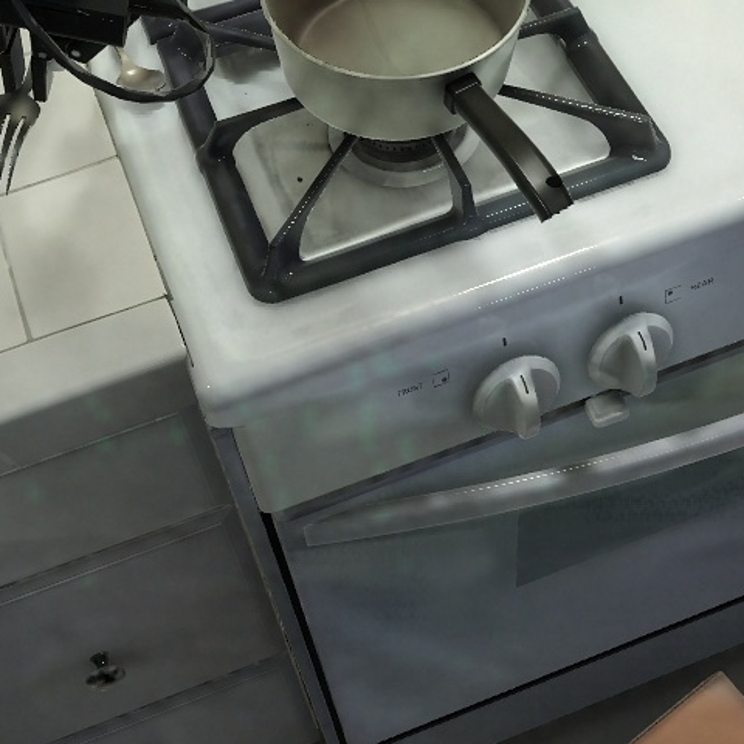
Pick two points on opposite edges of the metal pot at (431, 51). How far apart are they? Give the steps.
True size ~ 12.9 cm
Edge pixels: (292, 92), (514, 49)
Size in pixels = sqrt((514 - 292)**2 + (92 - 49)**2) = 226 px
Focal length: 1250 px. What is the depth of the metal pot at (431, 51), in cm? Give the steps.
Distance from the camera = focal length * true size / size in pixels = 1250 * 12.9 / 226 = 71.3 cm
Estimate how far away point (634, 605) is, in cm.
112.2
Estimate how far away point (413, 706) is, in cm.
111.9
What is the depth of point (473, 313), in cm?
69.1
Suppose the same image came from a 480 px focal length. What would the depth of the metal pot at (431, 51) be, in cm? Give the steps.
Distance from the camera = focal length * true size / size in pixels = 480 * 12.9 / 226 = 27.4 cm
